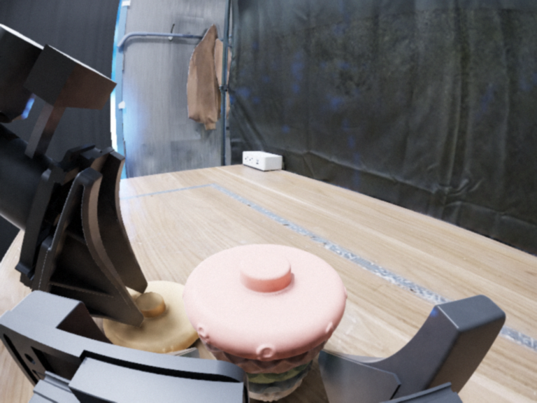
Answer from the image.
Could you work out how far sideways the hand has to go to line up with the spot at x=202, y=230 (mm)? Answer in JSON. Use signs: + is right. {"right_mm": -89}
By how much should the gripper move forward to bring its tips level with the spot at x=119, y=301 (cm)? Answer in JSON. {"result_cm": 2.4}
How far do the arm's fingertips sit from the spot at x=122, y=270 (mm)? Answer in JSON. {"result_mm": 139}
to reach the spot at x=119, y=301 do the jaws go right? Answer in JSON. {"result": false}
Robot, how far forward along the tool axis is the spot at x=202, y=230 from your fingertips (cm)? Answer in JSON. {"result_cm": 25.7}
